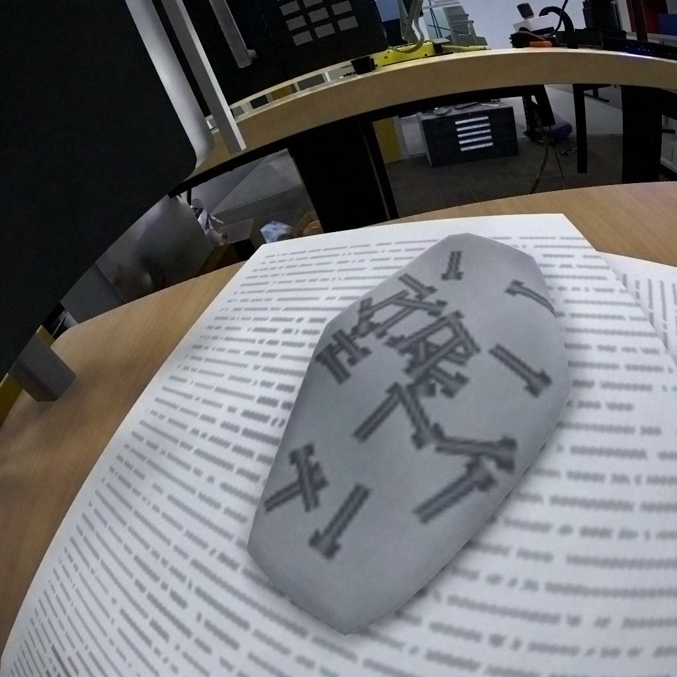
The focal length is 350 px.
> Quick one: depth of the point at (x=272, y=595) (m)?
0.058
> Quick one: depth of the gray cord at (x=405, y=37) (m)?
0.545
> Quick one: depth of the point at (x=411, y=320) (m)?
0.079
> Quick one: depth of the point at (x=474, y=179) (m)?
1.905
